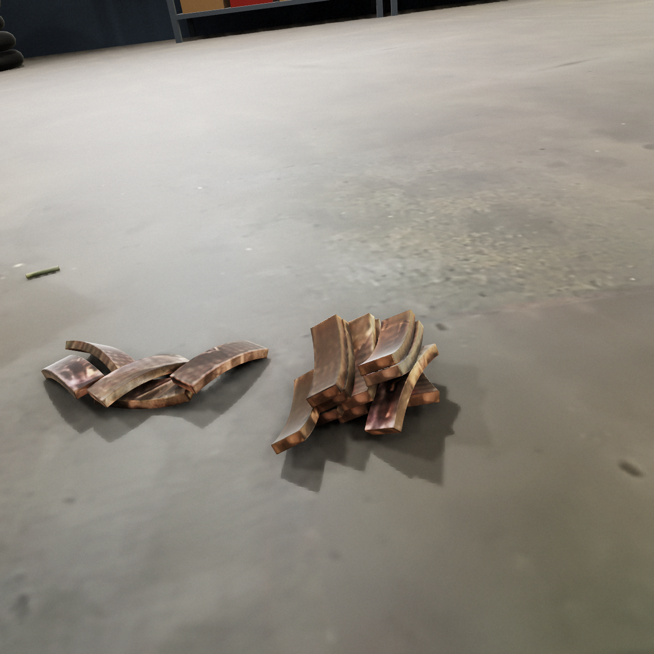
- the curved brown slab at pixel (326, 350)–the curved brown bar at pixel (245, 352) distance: 6.0 cm.
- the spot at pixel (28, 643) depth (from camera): 21.6 cm.
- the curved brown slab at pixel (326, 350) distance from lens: 31.7 cm.
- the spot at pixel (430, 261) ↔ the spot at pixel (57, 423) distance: 30.5 cm.
